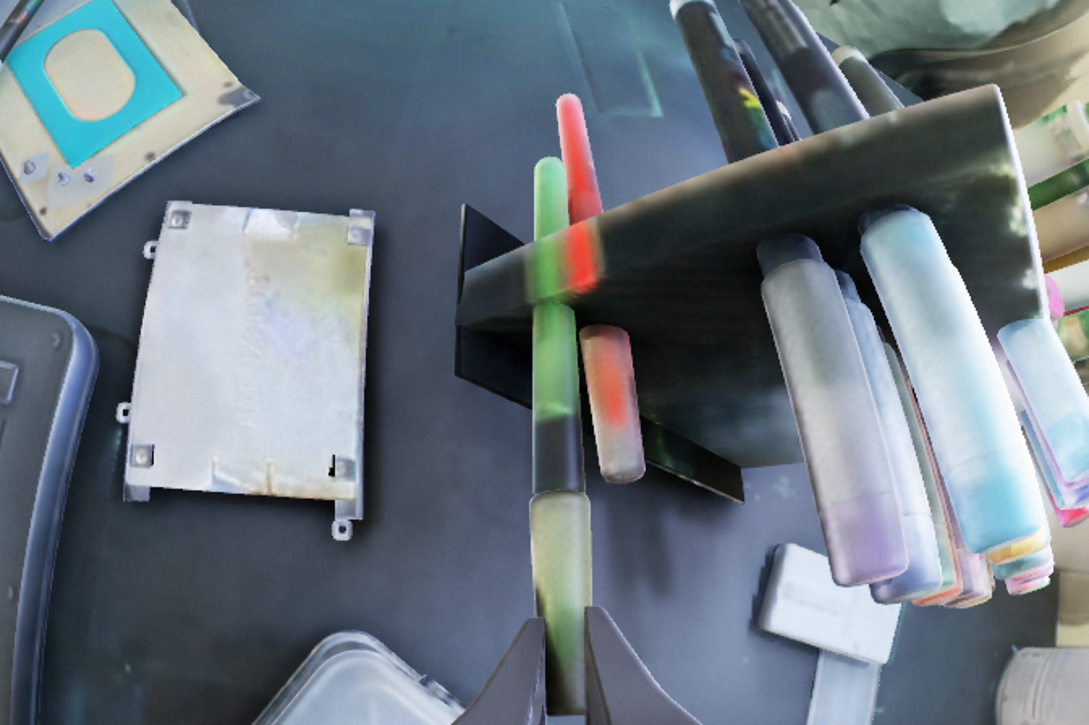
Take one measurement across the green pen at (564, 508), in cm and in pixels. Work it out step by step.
Physical span ≈ 1.1 cm
Opposite edges: (529, 510), (590, 508)
Span in pixels = √((590 − 529)² + (510 − 508)²) = 61 px
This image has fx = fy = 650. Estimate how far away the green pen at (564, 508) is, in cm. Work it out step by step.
Depth = focal length × physical span ÷ span in pixels = 650 × 1.1 ÷ 61 = 11.7 cm
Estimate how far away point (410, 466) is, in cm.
20.2
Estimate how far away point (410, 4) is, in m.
0.23
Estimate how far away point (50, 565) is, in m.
0.14
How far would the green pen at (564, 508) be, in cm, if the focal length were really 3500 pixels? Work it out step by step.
Depth = focal length × physical span ÷ span in pixels = 3500 × 1.1 ÷ 61 = 63.1 cm
